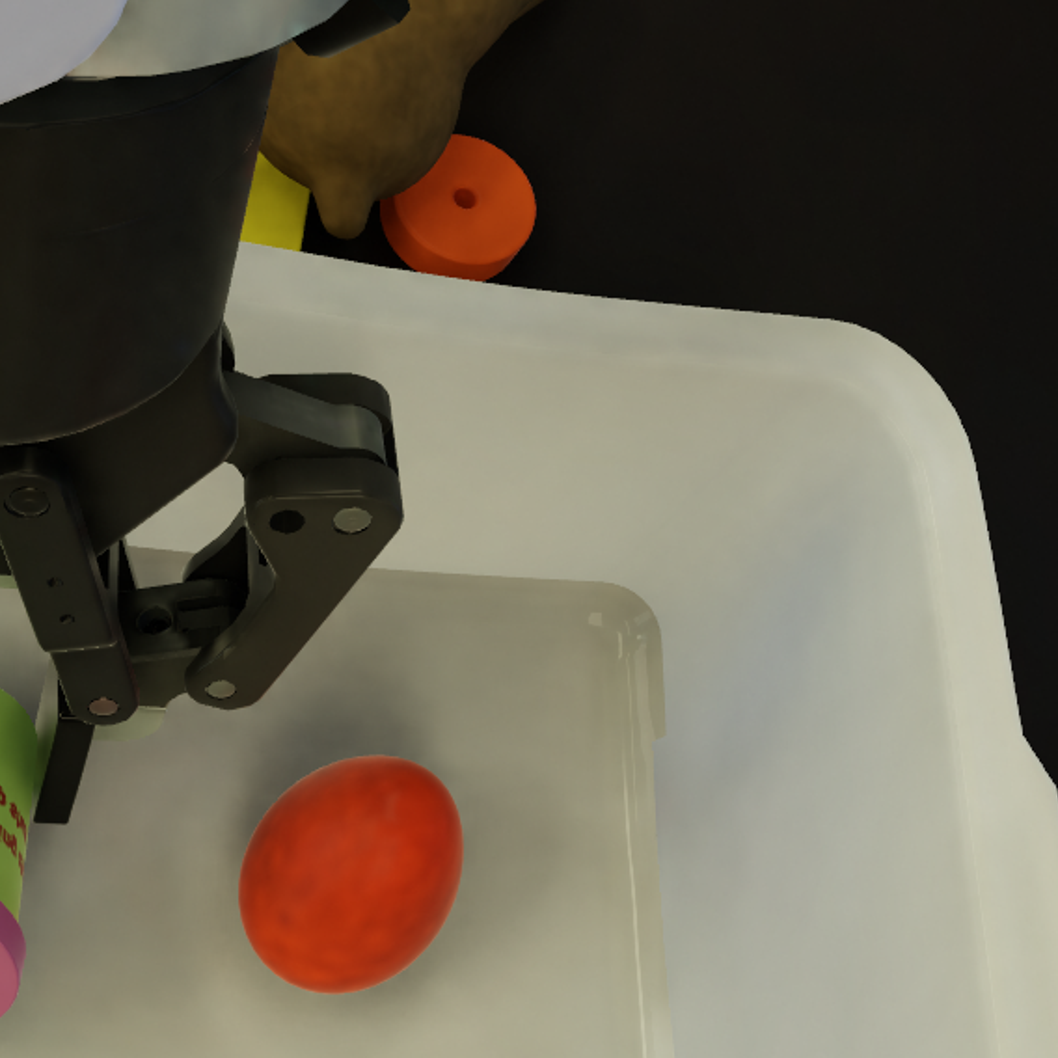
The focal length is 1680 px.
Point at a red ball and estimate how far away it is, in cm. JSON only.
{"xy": [358, 881], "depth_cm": 30.6}
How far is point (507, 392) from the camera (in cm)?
30.5
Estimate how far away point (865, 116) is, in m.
0.447
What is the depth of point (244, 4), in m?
0.157
